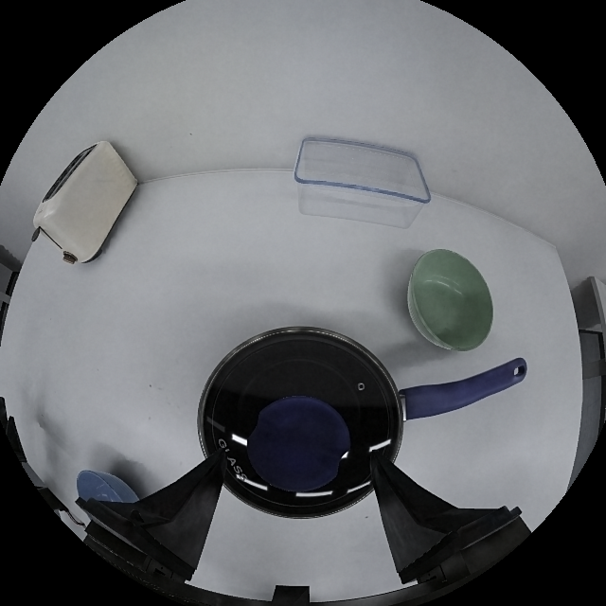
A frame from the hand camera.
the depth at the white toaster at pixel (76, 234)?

0.241 meters

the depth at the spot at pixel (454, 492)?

0.186 meters

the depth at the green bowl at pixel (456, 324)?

0.265 meters

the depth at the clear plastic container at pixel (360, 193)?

0.265 meters

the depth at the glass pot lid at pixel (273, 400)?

0.150 meters

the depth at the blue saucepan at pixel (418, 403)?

0.169 meters

